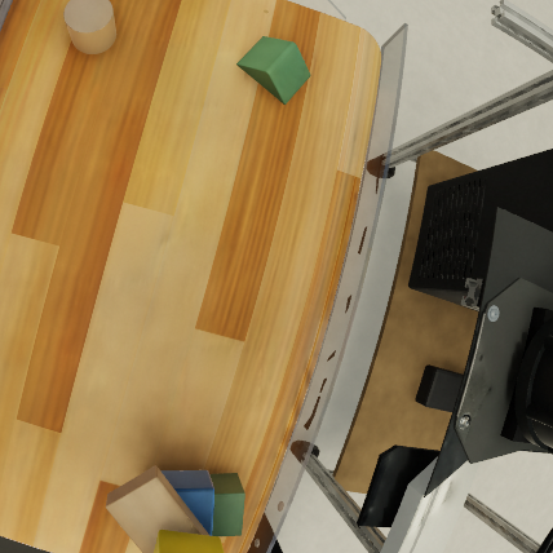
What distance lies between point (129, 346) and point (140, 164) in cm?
10.6

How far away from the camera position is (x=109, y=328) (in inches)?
10.32

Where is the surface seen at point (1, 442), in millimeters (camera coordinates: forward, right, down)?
(246, -161, 103)

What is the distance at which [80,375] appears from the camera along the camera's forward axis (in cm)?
25.8

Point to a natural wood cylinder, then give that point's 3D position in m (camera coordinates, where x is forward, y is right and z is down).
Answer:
[93,21], at (0.229, -0.093, -0.144)

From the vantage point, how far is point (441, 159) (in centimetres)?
73.7

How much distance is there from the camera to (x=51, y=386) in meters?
0.254

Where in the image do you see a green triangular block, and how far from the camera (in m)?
(288, 73), 0.276 m

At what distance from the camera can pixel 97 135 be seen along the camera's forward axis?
259 millimetres

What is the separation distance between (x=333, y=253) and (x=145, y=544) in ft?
0.637

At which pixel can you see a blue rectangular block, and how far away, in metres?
[190, 482], 0.227 metres

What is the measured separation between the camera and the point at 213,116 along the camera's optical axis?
27.7cm

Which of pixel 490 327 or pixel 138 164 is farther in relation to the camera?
pixel 490 327

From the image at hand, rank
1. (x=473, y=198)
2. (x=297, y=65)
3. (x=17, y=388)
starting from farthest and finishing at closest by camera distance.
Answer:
(x=473, y=198)
(x=297, y=65)
(x=17, y=388)

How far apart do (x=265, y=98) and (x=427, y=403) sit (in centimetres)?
55.6

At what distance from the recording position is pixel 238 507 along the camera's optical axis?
0.833 ft

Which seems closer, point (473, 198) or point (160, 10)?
point (160, 10)

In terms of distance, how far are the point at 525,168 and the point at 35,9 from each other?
50.9 centimetres

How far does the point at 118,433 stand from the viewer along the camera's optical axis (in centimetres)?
26.4

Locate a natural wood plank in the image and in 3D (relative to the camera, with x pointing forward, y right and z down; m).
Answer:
(137, 509), at (0.197, -0.058, 0.108)

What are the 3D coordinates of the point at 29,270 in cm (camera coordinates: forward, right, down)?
(25.0, -14.0, -0.4)
